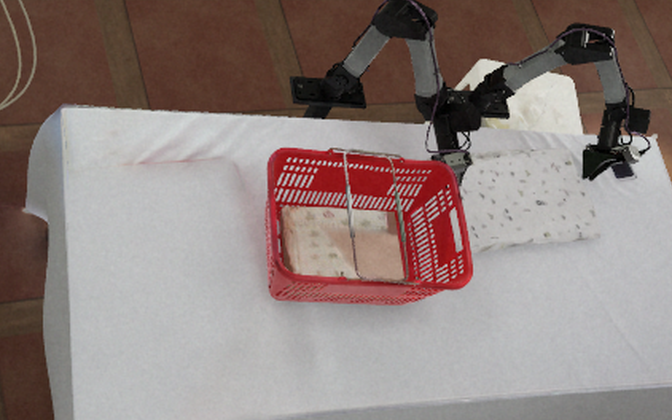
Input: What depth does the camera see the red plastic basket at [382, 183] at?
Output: That's 2.28m.
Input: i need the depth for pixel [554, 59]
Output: Looks like 2.45m.
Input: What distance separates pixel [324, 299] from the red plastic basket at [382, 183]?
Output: About 0.32m apart.
